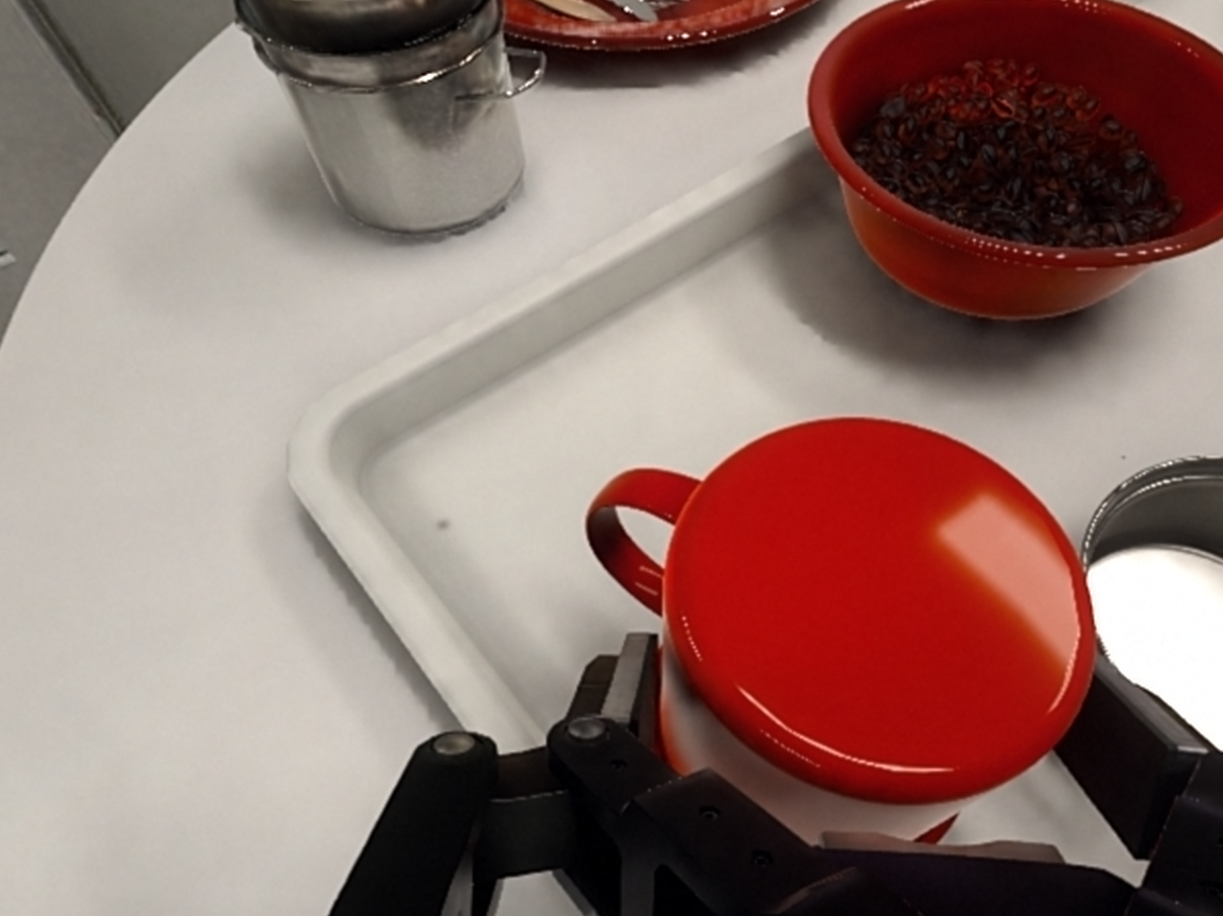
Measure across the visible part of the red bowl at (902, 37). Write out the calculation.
Actual size ≈ 15.4 cm
Edge pixels: (851, 222), (1210, 42)
Apparent size = √((1210 − 851)² + (222 − 42)²) = 402 px
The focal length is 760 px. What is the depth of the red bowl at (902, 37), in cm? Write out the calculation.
Depth = focal length × actual size / apparent size = 760 × 15.4 / 402 = 29.1 cm
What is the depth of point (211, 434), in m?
0.28
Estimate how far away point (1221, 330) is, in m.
0.30
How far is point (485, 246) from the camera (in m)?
0.33
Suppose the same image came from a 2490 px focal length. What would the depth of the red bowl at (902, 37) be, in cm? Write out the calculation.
Depth = focal length × actual size / apparent size = 2490 × 15.4 / 402 = 95.4 cm
